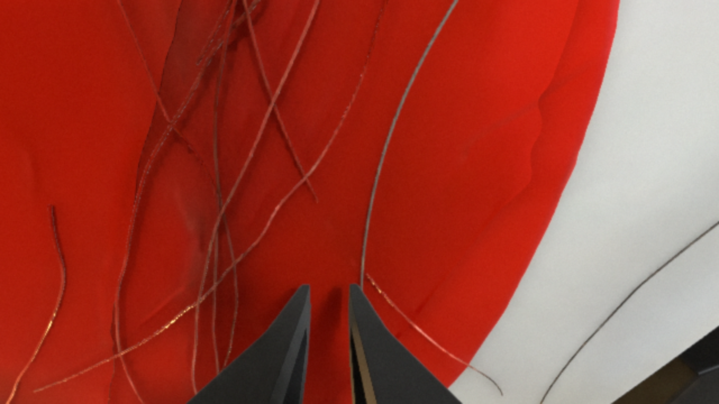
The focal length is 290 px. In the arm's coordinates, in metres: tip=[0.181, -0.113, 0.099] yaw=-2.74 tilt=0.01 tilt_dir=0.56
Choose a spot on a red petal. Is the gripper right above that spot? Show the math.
Red petal: pixel (478, 170)
Going straight down, the gripper lands at: (331, 269)
Error right in the picture ≈ 0.054 m
Error up in the picture ≈ 0.045 m
Picture right, in the arm's axes = (cos(yaw), sin(yaw)) = (cos(-2.74), sin(-2.74)) = (-0.920, -0.391)
Picture up, in the arm's axes = (-sin(yaw), cos(yaw)) = (0.391, -0.920)
Move = error right × picture right + error up × picture up = 0.054 × (-0.920, -0.391) + 0.045 × (0.391, -0.920) = (-0.032, -0.063) m
Goal = tip + move = (0.181, -0.113) + (-0.032, -0.063) = (0.149, -0.176) m
Distance to move = √((-0.032)² + (-0.063)²) = 0.071 m
Lined up (within 0.02 m)? 0.071 ≥ 0.02, so no
